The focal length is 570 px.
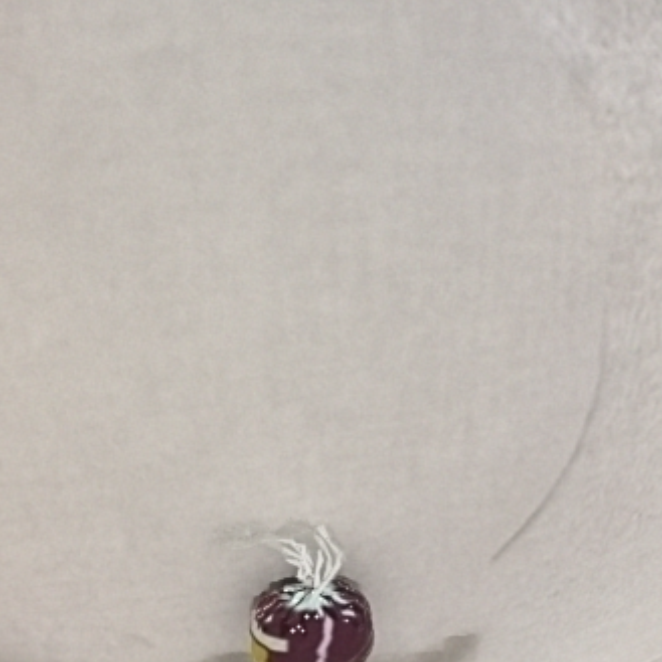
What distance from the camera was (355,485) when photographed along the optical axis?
107 mm

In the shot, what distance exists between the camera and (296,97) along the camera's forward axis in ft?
0.253

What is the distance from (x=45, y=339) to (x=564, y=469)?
11.1 cm

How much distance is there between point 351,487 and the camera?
10.7cm

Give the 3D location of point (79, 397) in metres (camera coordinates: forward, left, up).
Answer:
(0.086, 0.041, -0.011)

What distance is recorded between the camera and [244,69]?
0.242 feet

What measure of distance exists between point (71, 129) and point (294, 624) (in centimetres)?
9.5

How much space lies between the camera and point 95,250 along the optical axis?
0.078 metres

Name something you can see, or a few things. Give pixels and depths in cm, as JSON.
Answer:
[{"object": "wrapped candy", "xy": [306, 632], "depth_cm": 9.8}]

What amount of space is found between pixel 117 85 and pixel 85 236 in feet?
0.074

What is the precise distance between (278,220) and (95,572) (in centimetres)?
7.9

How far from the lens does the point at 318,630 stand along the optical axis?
0.099 metres

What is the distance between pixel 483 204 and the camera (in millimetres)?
90

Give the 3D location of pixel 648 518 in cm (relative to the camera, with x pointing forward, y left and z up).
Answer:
(13.9, -9.2, -5.3)

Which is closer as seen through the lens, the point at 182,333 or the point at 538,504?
the point at 182,333

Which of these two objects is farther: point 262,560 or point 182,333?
point 262,560

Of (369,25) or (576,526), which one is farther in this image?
(576,526)

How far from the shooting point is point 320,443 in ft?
0.331
